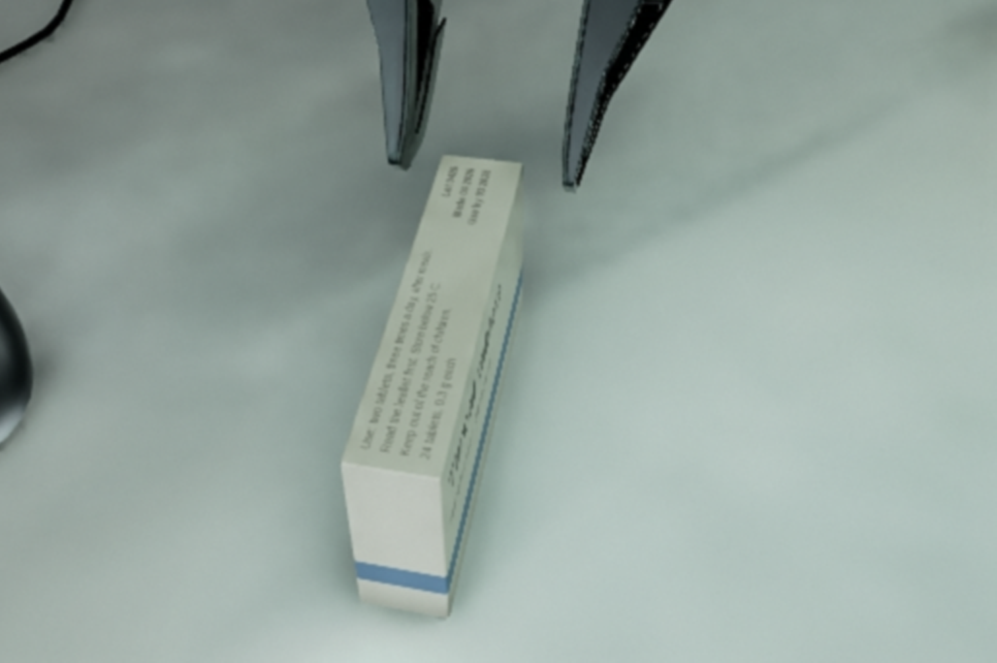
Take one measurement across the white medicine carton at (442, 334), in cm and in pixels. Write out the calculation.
Physical span ≈ 13.2 cm
Endpoints: (380, 604), (483, 159)
Span in pixels = √((483 − 380)² + (604 − 159)²) = 457 px
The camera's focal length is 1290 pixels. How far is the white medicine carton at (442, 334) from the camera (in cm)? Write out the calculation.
Depth = focal length × physical span / span in pixels = 1290 × 13.2 / 457 = 37.3 cm
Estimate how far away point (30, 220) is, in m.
0.481
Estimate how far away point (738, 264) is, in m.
0.437
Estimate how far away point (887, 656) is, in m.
0.329
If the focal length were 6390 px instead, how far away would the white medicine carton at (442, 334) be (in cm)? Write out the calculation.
Depth = focal length × physical span / span in pixels = 6390 × 13.2 / 457 = 184.6 cm
